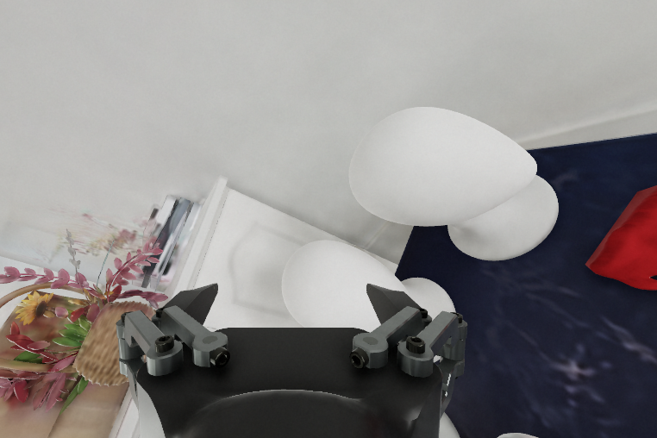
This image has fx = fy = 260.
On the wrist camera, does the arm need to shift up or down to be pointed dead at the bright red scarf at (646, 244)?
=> Up.
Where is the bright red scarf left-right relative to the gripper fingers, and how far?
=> Right: 386 millimetres.
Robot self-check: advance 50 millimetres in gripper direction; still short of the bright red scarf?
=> Yes.
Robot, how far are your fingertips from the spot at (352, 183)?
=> ~250 millimetres.
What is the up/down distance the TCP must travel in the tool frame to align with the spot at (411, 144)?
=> Up: 125 millimetres.
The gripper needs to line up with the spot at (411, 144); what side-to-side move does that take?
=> Right: 141 millimetres.
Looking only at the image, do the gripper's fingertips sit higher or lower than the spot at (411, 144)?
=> Lower.
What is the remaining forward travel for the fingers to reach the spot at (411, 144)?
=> ~131 millimetres.
